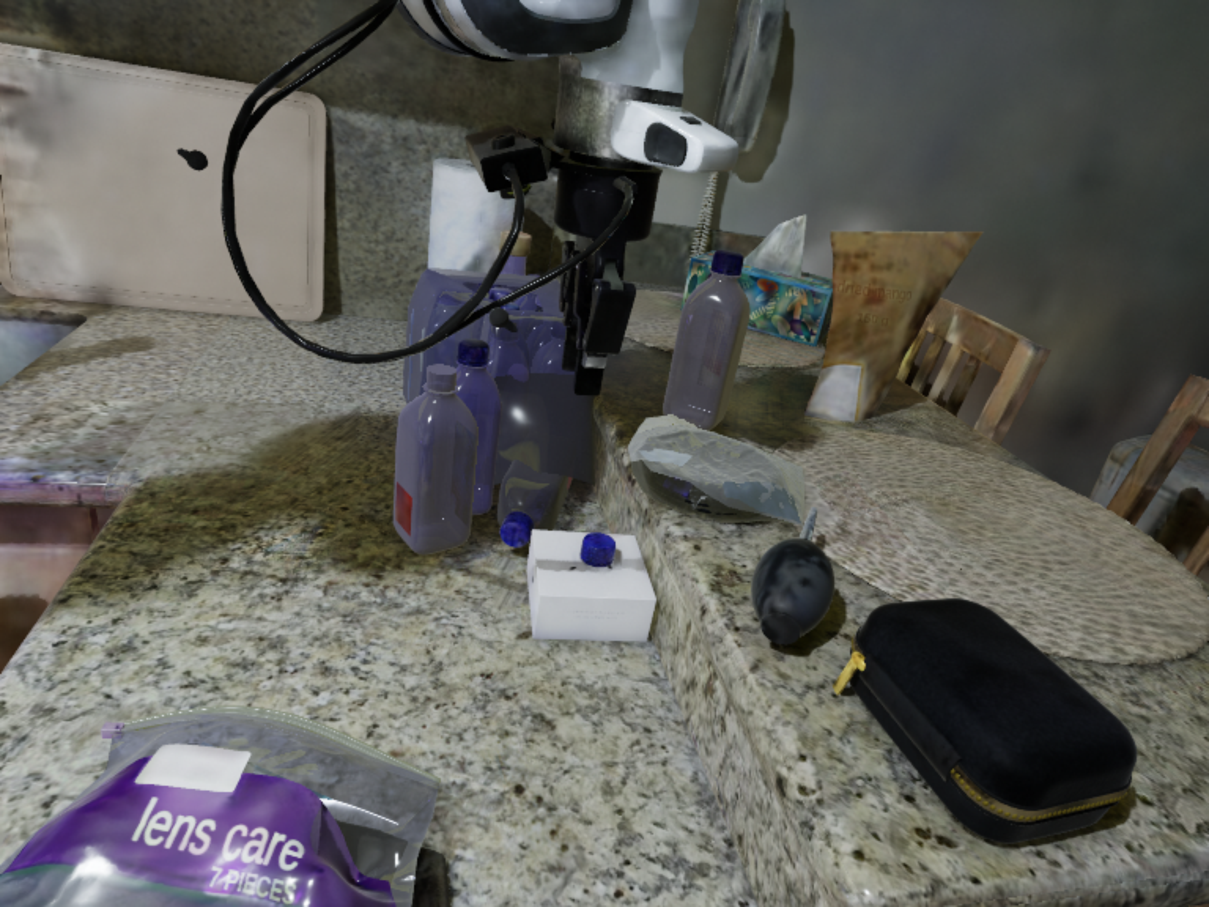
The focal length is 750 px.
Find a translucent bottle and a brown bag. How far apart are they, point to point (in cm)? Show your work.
Translucent bottle: pixel (717, 356), depth ≈ 74.9 cm
Brown bag: pixel (868, 281), depth ≈ 84.1 cm
Offset in the image plane ≈ 20.8 cm
Depth offset = 84.1 − 74.9 = 9.2 cm
Total distance = √(offset in the image plane² + depth offset²) = √(20.8² + 9.2²) = 22.7 cm
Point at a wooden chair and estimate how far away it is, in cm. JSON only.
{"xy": [1014, 367], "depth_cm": 102.2}
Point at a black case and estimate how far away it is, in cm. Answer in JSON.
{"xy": [970, 668], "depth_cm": 39.7}
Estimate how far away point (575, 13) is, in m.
0.436
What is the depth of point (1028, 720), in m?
0.368
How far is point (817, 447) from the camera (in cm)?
78.7
